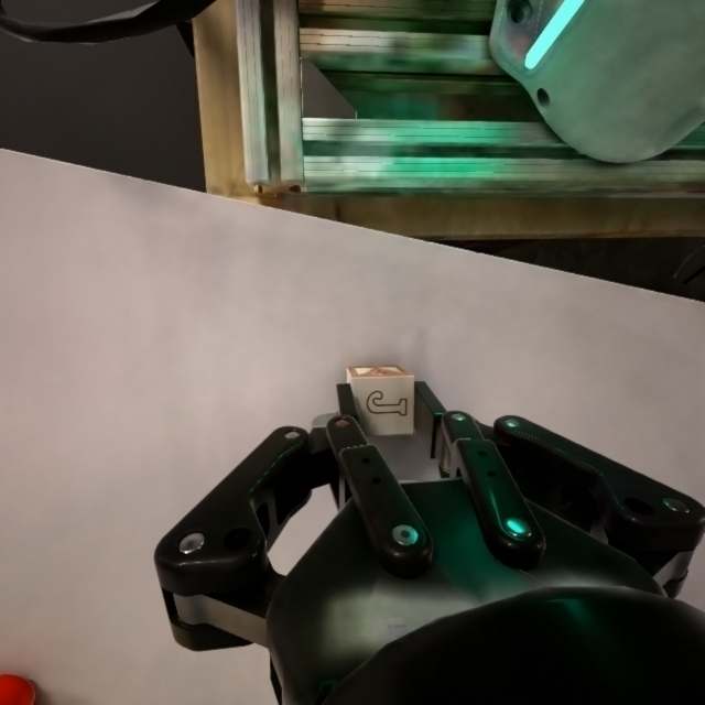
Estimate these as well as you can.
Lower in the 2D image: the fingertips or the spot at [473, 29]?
the fingertips
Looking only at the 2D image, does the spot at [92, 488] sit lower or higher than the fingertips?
lower
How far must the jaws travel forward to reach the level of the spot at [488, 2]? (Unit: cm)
10.7 cm
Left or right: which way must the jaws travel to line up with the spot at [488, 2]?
right
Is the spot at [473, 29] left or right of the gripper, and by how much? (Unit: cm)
7.7 cm to the right
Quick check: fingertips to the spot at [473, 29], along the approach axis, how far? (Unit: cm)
11.5 cm
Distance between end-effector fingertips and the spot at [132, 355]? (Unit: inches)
5.2 in
